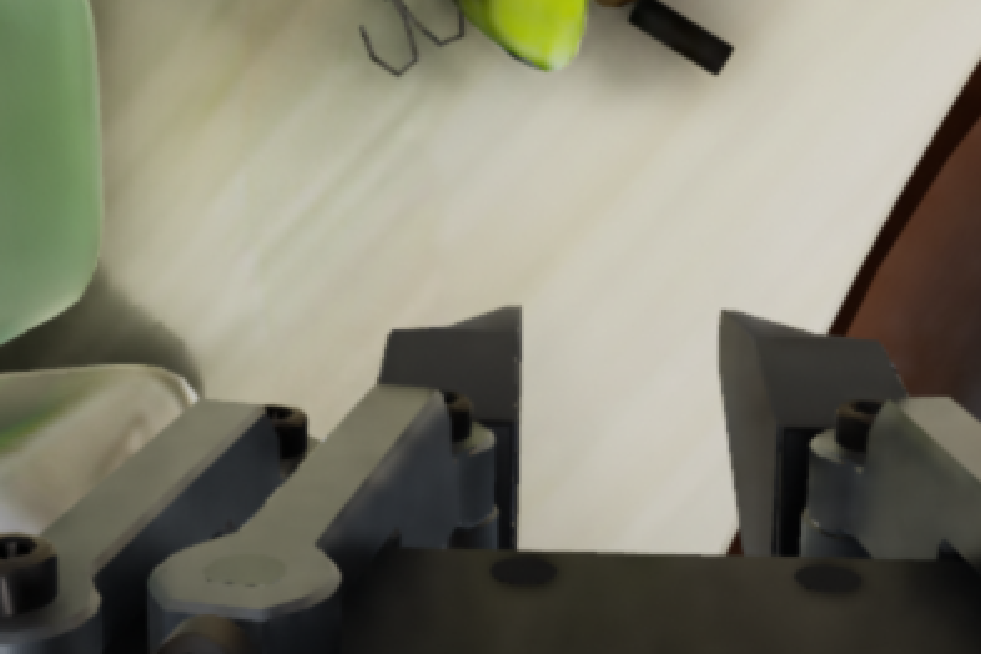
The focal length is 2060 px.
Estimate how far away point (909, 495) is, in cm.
14.7
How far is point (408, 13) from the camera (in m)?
0.30
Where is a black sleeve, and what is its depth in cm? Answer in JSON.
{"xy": [647, 18], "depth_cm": 29.8}
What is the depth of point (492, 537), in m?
0.16
